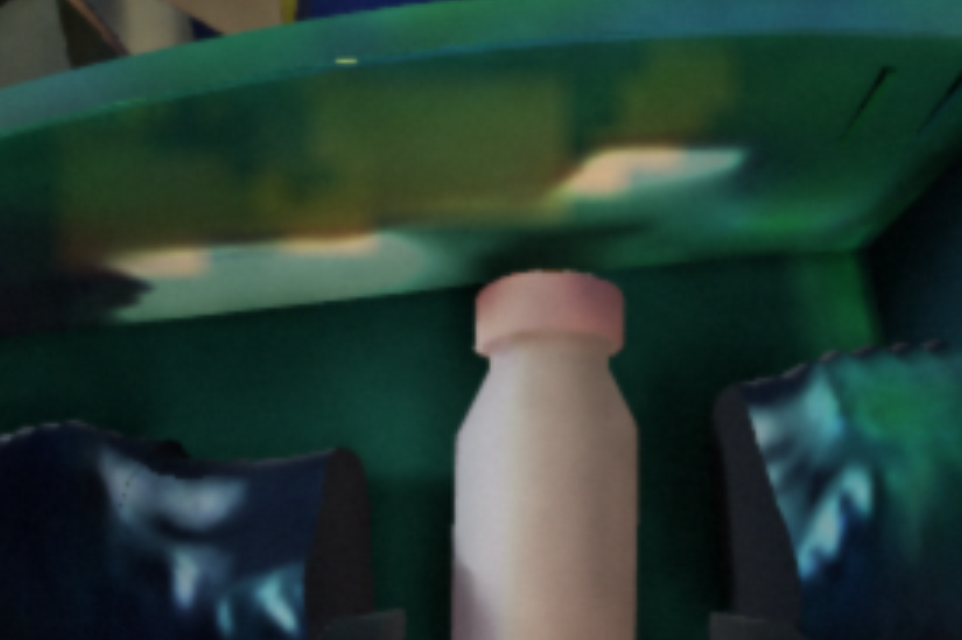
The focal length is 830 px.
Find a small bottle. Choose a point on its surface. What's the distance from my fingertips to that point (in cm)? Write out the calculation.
Where the fingertips would meet: pixel (557, 616), depth ≈ 22.9 cm
Small bottle: pixel (543, 477), depth ≈ 28.4 cm
Ahead = object depth − fingertip depth = 28.4 − 22.9 = 5.5 cm
Right of the fingertips ≈ -0.2 cm
Down from the fingertips ≈ -3.5 cm
Straight-line distance = √(ahead² + right² + down²) = √(5.5² + (-0.2)² + (-3.5)²) = 6.5 cm
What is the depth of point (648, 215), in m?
0.32
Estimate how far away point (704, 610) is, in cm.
34.6
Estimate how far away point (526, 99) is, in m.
0.23
